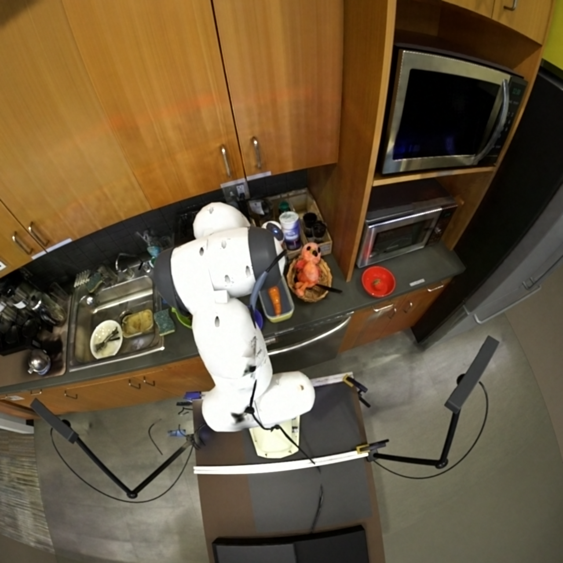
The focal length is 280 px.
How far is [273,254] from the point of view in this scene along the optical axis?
40.2cm

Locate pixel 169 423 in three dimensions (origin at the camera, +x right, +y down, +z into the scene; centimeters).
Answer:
(-77.7, 98.4, 162.5)

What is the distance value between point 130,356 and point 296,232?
2.841 feet

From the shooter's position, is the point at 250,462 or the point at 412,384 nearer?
the point at 250,462

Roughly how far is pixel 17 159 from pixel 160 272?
614 millimetres

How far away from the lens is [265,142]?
70.4 cm

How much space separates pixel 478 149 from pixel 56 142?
121.3 cm

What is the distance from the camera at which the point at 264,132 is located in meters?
0.676

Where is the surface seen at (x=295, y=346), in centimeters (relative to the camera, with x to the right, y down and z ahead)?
(5.5, 26.0, 108.3)

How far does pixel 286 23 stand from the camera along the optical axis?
431 mm

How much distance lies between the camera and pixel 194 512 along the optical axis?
50.74 inches

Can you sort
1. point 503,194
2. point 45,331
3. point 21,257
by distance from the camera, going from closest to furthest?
point 21,257 < point 503,194 < point 45,331

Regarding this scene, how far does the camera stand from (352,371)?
1753 millimetres

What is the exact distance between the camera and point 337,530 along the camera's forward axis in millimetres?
608

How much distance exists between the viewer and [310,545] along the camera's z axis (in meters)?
0.558

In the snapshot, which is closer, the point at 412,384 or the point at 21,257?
the point at 21,257

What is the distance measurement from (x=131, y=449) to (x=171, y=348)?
1.229m
